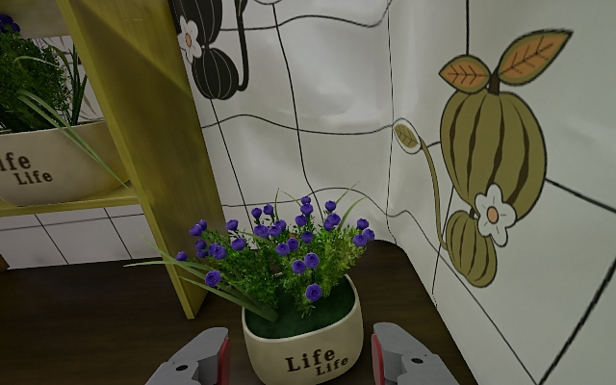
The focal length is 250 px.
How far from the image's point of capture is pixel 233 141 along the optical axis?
34.2 centimetres

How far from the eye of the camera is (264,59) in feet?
0.891

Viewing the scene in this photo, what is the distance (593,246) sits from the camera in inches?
4.24

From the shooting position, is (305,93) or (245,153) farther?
(245,153)

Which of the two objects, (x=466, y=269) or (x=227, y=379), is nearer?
(x=227, y=379)

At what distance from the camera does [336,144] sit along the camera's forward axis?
0.321 metres

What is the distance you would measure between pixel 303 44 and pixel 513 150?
21.7 cm

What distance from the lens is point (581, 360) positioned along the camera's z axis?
0.119m

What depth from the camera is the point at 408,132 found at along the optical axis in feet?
0.795

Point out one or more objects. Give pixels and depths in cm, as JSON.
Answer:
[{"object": "purple flowered plant", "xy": [316, 346], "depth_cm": 19.7}]

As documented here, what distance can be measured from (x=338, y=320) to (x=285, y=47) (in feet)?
0.898

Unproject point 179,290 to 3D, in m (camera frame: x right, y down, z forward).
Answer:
(-0.148, 0.112, 0.282)

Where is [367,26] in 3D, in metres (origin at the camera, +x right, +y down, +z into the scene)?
(0.060, -0.169, 0.249)

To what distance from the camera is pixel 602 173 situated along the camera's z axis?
0.099 metres

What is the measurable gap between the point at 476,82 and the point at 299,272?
0.528ft

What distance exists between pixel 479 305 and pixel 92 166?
0.360 metres

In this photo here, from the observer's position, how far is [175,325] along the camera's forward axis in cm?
29.5

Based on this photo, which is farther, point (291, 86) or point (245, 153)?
point (245, 153)
